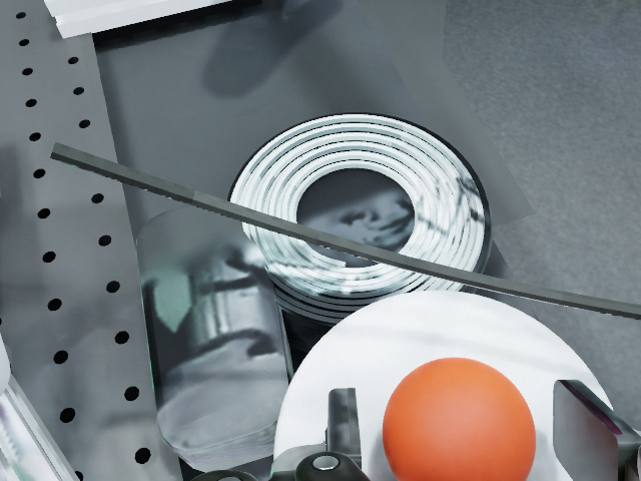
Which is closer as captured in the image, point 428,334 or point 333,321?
point 428,334

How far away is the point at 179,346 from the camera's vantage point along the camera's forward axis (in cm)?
22.5

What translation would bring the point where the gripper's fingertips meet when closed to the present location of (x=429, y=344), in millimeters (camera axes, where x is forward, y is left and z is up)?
(27, 1, 14)

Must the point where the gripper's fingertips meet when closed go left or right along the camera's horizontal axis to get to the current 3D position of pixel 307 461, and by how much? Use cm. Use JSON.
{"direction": "left", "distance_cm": 3.9}

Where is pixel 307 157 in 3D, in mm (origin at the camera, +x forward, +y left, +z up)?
(269, 6, 37)

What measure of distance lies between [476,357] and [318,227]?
0.094 m

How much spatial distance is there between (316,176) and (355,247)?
0.346ft

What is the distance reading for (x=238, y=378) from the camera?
218 millimetres

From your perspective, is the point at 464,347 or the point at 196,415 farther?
the point at 196,415

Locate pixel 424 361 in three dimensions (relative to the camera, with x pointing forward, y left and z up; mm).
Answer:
(189, -33, -38)

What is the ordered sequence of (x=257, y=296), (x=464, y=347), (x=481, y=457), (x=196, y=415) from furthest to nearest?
(x=257, y=296), (x=196, y=415), (x=464, y=347), (x=481, y=457)

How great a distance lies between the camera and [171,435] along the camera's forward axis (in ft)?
0.684

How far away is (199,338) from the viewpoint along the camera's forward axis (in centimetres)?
22.6

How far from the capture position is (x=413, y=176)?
10.28 inches

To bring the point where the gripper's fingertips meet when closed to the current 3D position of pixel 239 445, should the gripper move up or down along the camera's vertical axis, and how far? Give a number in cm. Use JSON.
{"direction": "down", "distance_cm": 2.4}

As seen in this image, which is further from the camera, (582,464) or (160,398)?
(160,398)

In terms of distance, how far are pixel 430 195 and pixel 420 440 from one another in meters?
0.136

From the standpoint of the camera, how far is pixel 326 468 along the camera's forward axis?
0.113m

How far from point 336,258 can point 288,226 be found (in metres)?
0.087

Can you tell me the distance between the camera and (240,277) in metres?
0.239

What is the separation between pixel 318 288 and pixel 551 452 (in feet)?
0.336

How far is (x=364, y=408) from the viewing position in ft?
0.598

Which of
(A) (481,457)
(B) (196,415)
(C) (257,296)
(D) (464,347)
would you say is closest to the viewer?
(A) (481,457)

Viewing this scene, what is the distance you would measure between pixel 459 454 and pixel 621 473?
34 mm

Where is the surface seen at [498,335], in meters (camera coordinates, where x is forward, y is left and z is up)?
(0.192, -0.058, -0.031)

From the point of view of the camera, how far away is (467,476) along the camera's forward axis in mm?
138

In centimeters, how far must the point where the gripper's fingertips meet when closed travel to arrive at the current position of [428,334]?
3.4
